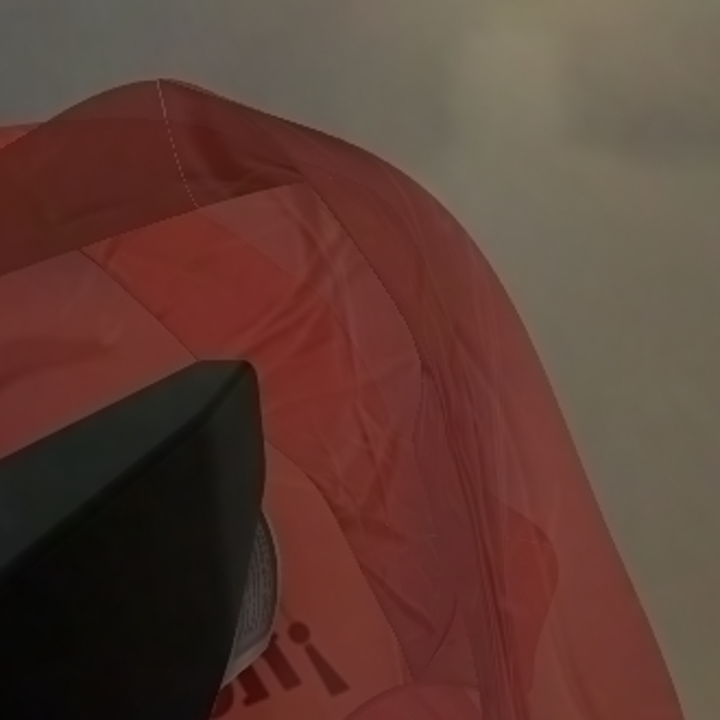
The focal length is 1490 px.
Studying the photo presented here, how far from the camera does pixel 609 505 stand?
34.1 cm

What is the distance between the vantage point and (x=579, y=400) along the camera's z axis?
342mm

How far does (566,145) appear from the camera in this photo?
345mm

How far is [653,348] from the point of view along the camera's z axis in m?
0.34

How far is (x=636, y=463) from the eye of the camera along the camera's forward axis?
34.0cm

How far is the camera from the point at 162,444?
92 millimetres

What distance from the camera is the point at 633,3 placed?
34.4 centimetres

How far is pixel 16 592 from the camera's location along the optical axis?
0.07m

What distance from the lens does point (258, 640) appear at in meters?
0.33
